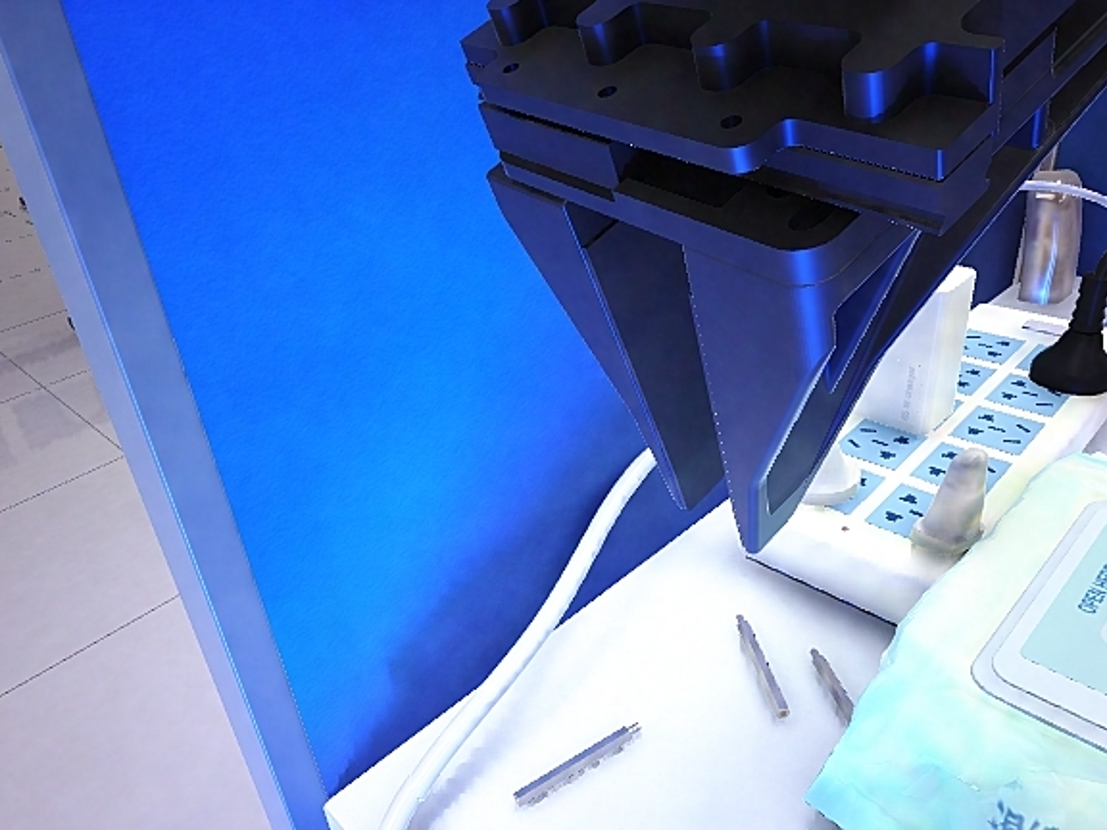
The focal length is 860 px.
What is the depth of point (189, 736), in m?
1.271
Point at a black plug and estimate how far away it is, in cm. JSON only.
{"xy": [1056, 364], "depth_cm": 41.7}
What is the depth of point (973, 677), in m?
0.254
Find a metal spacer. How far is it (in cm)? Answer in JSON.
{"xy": [525, 792], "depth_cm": 28.3}
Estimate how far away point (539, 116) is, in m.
0.115
